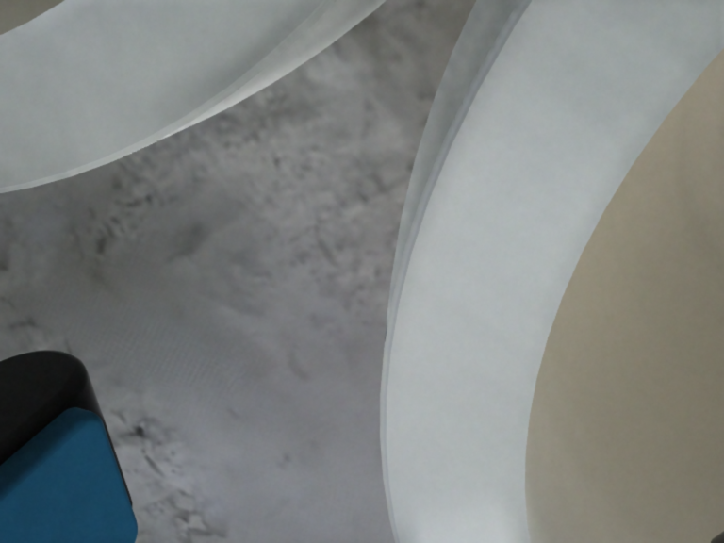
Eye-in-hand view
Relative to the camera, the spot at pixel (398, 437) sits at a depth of 112 millimetres.
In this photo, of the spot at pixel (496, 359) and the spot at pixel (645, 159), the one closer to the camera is the spot at pixel (496, 359).
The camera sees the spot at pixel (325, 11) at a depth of 95 millimetres.
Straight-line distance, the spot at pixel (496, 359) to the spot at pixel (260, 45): 48 millimetres.
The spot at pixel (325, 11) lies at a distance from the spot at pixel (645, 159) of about 152 millimetres.
